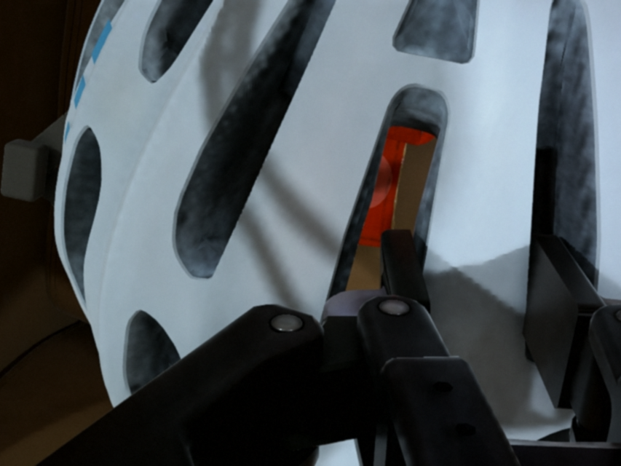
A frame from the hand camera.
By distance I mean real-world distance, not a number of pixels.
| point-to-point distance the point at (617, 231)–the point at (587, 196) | 1.0 centimetres. |
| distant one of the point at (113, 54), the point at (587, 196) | The point at (113, 54). |
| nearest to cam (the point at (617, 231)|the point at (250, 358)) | The point at (250, 358). |
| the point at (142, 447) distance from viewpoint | 8.8 centimetres. |
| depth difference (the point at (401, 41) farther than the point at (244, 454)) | 3.2 centimetres. |
